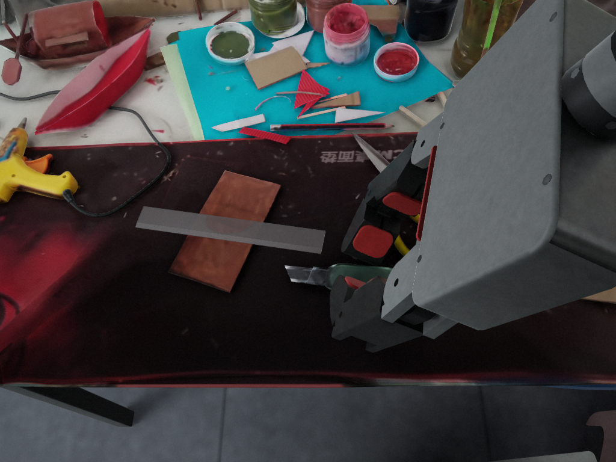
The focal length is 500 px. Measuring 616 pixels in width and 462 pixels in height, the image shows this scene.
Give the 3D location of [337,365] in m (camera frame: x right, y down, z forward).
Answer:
(0.028, 0.127, 0.474)

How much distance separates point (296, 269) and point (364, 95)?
268 mm

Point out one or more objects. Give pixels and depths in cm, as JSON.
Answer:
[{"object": "pink paint jar", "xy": [351, 46], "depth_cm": 63.9}, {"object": "red model boat", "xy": [95, 99], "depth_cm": 62.9}, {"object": "yellow glue gun", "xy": [32, 180], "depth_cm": 58.7}, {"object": "brown cardboard boat model", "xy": [57, 43], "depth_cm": 65.2}, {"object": "translucent ruler", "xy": [267, 236], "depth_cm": 54.2}, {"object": "white paper scrap", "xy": [302, 44], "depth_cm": 69.3}]

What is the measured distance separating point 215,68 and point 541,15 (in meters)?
0.48

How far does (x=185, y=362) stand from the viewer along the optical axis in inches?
19.17

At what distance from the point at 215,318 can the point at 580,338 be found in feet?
1.15

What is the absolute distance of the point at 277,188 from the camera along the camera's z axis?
57.5 centimetres

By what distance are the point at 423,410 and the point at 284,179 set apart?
0.80 metres

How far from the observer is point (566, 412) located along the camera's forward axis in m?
1.14

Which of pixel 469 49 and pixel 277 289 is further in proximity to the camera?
pixel 469 49

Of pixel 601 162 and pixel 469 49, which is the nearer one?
pixel 601 162

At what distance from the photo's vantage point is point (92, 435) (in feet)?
3.86

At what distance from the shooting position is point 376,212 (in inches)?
18.79

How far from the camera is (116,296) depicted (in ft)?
1.73

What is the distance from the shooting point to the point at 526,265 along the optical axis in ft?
0.73

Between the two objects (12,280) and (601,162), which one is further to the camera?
(12,280)

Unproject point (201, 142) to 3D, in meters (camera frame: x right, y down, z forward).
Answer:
(-0.132, -0.110, 0.622)

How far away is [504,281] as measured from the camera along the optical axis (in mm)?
238
